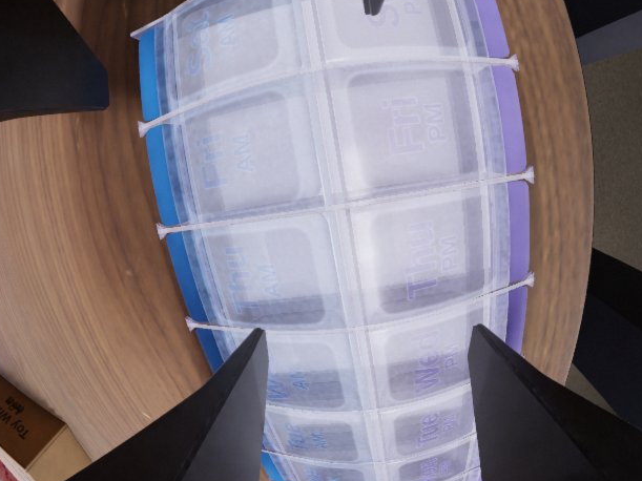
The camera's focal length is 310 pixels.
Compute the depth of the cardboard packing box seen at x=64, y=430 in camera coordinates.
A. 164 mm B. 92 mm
A
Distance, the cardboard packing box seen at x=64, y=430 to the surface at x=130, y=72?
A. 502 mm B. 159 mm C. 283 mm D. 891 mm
C
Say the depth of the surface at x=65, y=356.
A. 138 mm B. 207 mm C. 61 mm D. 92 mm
A
